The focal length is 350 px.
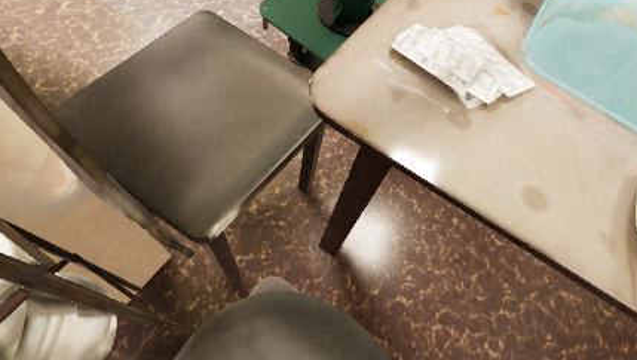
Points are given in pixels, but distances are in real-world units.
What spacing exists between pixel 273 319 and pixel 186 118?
394 mm

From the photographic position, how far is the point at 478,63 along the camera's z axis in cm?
43.0

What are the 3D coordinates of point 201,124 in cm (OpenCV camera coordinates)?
(-21.8, -11.0, 67.1)

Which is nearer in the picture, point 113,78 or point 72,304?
point 72,304

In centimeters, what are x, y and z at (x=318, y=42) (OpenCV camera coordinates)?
(0.5, -46.7, 113.2)

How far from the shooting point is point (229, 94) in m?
0.707

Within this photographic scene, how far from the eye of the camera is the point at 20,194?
0.486 metres

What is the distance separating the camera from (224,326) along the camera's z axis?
54.5cm

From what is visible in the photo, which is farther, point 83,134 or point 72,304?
point 83,134

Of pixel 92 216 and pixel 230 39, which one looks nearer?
pixel 92 216

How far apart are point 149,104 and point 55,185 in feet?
0.715

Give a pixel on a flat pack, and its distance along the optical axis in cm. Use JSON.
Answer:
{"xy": [440, 49], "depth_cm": 43.1}

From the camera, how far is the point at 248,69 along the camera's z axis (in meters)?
0.740

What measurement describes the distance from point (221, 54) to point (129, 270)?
1.803ft

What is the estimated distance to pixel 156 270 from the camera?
39.78 inches

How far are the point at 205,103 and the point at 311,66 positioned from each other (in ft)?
1.968

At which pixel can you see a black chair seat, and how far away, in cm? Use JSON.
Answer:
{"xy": [187, 133], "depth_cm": 66.0}

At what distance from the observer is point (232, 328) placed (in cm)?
54.8

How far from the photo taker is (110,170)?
61.5 cm
